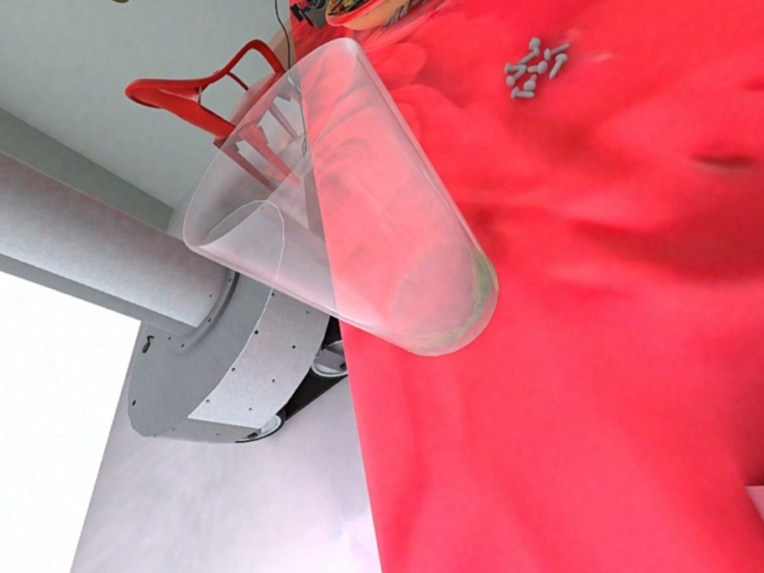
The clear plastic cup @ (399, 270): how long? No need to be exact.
7cm
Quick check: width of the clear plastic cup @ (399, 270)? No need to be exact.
4cm
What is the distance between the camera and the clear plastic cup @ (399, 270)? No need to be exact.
7cm
